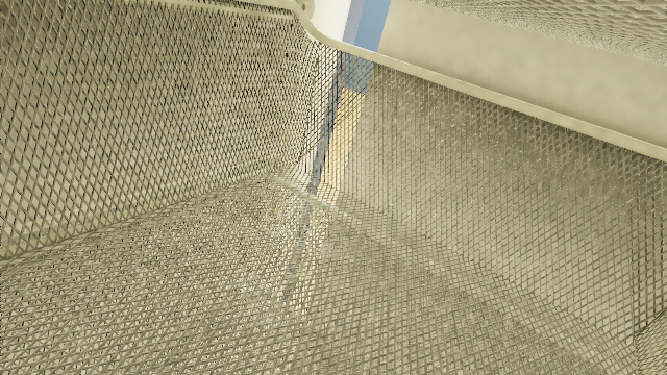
Tell me the distance from the viewpoint to the basket at <323, 39>. Use centimetres. Return JSON. -> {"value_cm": 43.1}
Which sits further from the lens, pixel <577, 178> or pixel <121, 11>? Return JSON. -> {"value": "pixel <577, 178>"}
At what distance from the camera does pixel <663, 130> appear (centimetres)? Return JSON. -> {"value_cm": 31.6}
Please tell me the depth of pixel <638, 188> as seen from the camera. Use centimetres. Return JSON. -> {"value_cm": 30.5}
Tell me how much more distant pixel <615, 119> is than pixel <57, 367>. Use centimetres. Return JSON. -> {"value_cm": 14.8}
